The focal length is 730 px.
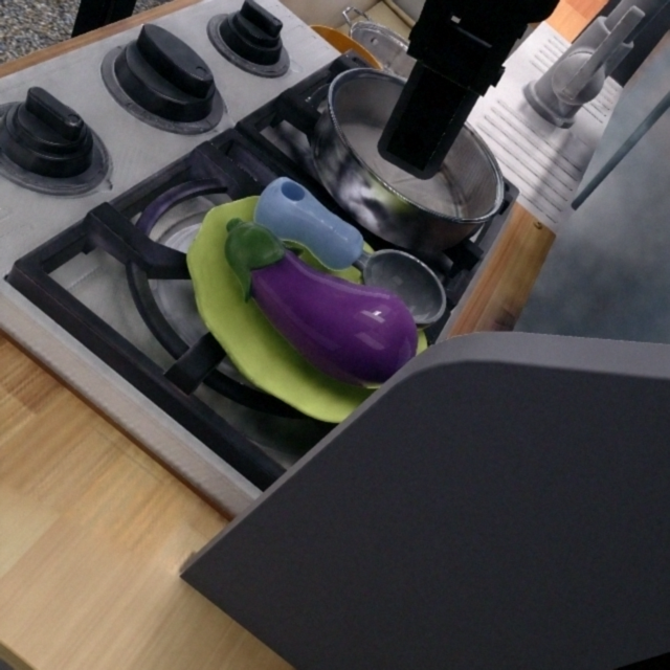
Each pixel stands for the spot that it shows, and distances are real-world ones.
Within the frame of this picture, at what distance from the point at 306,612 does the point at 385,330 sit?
3.55 inches

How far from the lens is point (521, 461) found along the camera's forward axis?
143 millimetres

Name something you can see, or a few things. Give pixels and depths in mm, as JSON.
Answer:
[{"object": "utensil", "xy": [300, 224], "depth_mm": 270}, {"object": "stove knob", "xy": [165, 67], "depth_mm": 327}, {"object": "purple eggplant", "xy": [360, 321], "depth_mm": 238}, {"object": "tap lever", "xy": [577, 68], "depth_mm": 523}]

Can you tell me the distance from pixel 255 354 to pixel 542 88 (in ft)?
1.405

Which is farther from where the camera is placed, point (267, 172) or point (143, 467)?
point (267, 172)

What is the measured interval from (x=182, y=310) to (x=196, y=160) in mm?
74

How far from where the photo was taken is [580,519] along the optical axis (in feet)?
0.476

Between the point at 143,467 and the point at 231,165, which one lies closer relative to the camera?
the point at 143,467

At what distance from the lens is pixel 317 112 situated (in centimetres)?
36.4

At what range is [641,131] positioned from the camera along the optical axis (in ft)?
1.208

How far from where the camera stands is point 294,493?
18.1 centimetres

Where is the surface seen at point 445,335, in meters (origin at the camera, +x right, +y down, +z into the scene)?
(0.053, 0.000, 0.352)

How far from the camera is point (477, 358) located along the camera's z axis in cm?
13.5

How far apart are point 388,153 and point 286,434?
107 millimetres

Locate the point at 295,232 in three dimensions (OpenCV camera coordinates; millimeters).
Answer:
(-15, -38, 273)

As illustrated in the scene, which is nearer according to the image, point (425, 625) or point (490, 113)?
point (425, 625)

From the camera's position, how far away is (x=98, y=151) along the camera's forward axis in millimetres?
299

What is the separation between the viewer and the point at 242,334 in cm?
24.9
